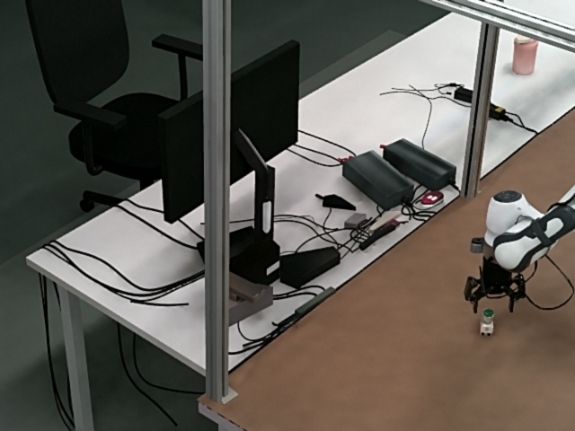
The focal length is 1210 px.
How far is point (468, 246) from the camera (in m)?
3.45
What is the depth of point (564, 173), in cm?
377.3
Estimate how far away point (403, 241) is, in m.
3.46
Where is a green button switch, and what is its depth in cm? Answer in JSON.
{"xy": [486, 327], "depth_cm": 310.2}
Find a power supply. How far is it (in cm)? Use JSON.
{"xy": [405, 156], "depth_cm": 373.8}
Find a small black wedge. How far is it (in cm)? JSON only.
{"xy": [328, 201], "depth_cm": 360.6}
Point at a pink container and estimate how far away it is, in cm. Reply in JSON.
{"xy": [519, 53], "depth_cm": 427.1}
